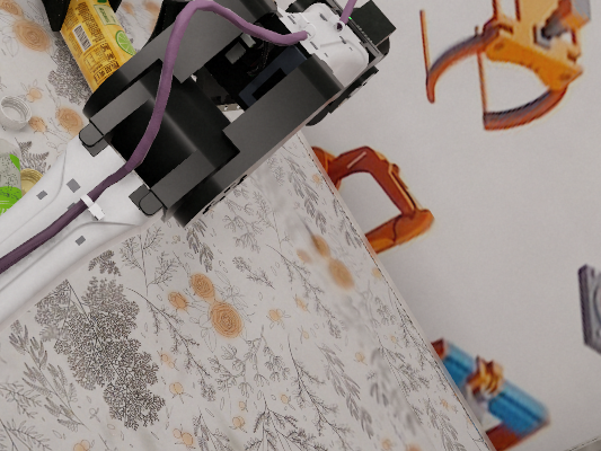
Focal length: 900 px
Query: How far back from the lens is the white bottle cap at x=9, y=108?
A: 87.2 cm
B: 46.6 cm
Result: A: 87.2 cm
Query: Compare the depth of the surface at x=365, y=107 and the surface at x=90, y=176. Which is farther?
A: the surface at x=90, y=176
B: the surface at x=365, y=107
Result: B: the surface at x=365, y=107
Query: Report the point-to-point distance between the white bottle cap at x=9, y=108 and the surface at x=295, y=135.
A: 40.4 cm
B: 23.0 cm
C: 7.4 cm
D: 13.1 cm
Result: A: 40.4 cm
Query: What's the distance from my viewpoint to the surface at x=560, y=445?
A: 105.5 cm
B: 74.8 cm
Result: A: 105.5 cm
